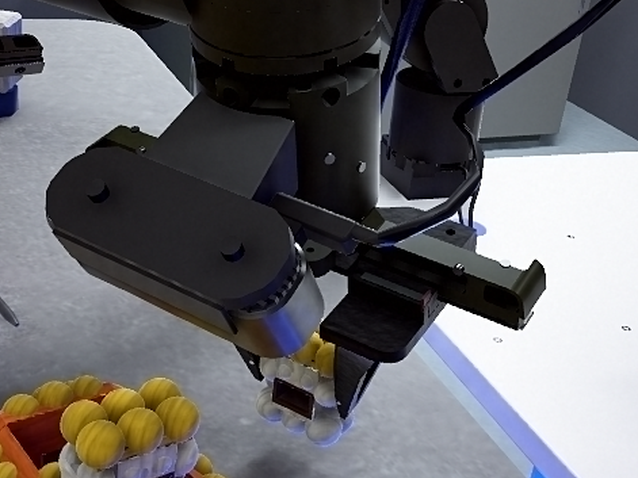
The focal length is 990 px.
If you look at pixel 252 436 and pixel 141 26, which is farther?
pixel 252 436

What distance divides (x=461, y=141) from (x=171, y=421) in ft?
1.321

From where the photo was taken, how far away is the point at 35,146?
67.0cm

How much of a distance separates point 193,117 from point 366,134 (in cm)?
5.3

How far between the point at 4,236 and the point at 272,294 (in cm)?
35.2

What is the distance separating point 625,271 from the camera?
1.992ft

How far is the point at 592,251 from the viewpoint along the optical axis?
628 mm

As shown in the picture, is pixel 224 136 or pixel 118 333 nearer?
pixel 224 136

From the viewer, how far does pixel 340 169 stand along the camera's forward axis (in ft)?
0.986

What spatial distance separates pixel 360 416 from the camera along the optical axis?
44.2cm

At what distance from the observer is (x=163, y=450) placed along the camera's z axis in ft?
0.972

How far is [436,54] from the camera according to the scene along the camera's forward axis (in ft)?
1.988

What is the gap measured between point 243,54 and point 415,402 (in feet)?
0.756

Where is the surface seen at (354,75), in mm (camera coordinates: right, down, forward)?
(10, -49, 295)

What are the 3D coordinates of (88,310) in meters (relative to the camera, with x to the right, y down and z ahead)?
(-0.114, 0.036, 0.494)

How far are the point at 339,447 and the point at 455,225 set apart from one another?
0.435ft

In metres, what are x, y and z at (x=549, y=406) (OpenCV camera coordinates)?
(0.108, 0.079, 0.467)

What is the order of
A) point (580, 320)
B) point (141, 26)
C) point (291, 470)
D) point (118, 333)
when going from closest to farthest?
1. point (141, 26)
2. point (291, 470)
3. point (118, 333)
4. point (580, 320)

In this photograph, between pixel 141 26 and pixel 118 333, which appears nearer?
pixel 141 26

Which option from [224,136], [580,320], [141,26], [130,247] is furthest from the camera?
[580,320]

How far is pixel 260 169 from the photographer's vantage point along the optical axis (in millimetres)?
263

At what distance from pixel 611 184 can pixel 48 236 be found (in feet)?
1.349

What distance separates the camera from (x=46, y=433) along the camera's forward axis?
1.128 ft
